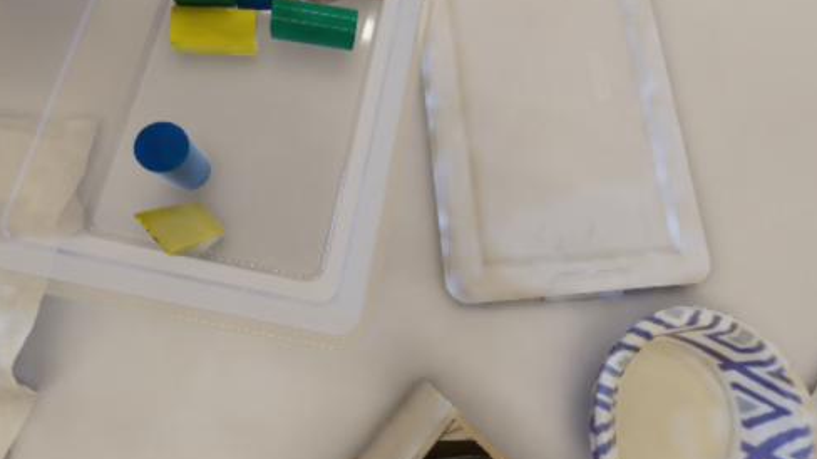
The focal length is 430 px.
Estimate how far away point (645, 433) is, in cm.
29.7
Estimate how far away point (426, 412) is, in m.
0.245
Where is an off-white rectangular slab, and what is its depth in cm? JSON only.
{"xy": [560, 128], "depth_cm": 33.2}
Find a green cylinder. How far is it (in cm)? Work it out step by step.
Pixel: (290, 15)
Endpoints: (271, 17), (356, 30)
Span in pixels = √((356 - 271)² + (30 - 17)²) = 86 px
Real span ≈ 5.9 cm
Depth = focal length × real span / span in pixels = 430 × 5.9 / 86 = 29.5 cm
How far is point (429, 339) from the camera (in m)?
0.294
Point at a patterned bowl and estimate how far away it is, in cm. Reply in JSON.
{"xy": [722, 392], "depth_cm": 30.6}
